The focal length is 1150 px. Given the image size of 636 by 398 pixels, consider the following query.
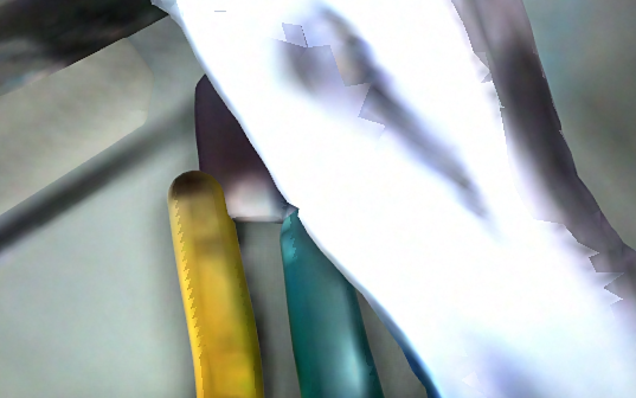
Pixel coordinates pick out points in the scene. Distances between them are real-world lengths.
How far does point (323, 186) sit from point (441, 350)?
3.5 centimetres

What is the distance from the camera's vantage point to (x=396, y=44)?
5.93 inches

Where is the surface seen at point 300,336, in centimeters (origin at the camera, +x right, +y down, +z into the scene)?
(-0.3, 2.3, 19.2)

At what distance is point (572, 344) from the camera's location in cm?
16.5

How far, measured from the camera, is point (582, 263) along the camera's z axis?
0.515 ft

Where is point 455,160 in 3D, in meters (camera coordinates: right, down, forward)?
(0.018, -0.005, 0.155)

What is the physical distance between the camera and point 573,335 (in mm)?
164

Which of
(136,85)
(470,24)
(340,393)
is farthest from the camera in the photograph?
(136,85)

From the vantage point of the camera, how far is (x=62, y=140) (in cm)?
21.1

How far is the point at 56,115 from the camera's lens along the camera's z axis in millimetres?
213

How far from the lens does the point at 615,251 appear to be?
155 mm

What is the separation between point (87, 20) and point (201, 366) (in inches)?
2.58

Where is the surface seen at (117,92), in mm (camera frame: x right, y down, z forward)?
(-38, -20, 216)

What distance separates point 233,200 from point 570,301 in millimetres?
66

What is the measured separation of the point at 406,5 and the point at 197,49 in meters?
0.031

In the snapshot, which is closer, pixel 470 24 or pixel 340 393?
pixel 470 24

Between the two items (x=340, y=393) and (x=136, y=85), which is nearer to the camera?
(x=340, y=393)

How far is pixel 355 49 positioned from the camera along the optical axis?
0.155 meters

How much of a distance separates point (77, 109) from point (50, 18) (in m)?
0.022

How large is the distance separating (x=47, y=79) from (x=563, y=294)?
0.107 metres

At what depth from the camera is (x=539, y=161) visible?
0.497 feet

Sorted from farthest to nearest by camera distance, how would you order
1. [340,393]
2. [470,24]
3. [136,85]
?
[136,85]
[340,393]
[470,24]
